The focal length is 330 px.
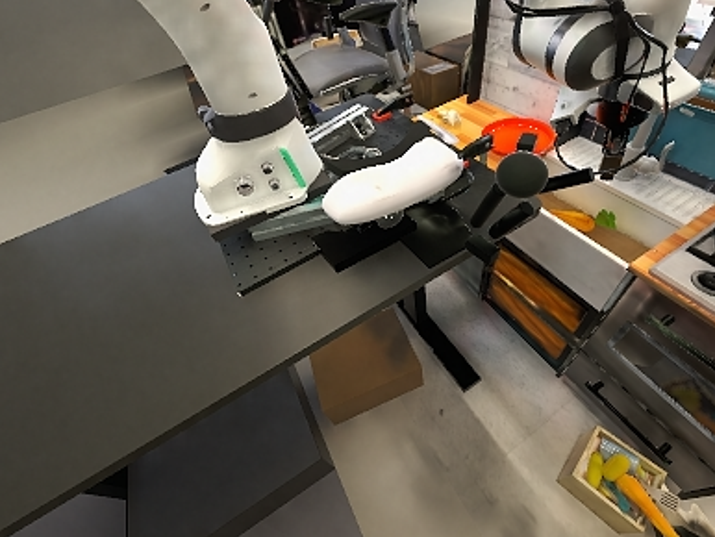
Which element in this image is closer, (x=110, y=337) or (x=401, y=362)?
(x=110, y=337)

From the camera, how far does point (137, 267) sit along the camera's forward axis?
604 millimetres

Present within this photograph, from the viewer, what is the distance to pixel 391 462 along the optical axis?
0.955 meters

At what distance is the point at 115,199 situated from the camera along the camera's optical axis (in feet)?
2.506

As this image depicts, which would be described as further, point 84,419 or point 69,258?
point 69,258

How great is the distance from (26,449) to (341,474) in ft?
2.376

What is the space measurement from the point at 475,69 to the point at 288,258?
83.4 centimetres

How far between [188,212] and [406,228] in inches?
17.94

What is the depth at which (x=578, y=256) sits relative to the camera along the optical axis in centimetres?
64.9

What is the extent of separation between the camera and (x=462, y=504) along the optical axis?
0.865m

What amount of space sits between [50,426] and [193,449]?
0.568 metres

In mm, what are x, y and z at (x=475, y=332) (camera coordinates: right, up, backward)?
(413, -212, -1127)

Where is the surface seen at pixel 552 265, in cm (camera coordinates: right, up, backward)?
(45.8, 1.1, -73.3)

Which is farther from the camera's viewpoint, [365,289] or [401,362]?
[401,362]

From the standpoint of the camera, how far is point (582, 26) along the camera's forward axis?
0.374m

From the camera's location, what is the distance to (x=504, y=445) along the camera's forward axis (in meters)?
0.917

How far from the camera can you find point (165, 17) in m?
0.336
